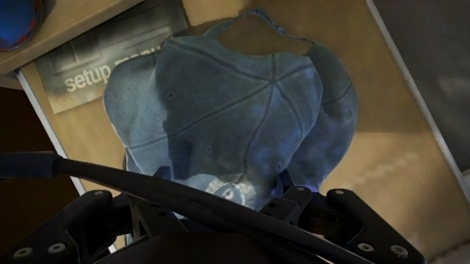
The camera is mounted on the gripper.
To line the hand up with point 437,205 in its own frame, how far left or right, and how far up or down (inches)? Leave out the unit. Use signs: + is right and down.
8.4, 2.5
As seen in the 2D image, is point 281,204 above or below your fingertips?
below
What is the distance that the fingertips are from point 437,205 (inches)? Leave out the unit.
9.3
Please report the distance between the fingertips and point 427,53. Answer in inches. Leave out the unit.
14.5
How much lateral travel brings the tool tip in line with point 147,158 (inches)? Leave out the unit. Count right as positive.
-2.2
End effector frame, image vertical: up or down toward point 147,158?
up
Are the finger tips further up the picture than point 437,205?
yes
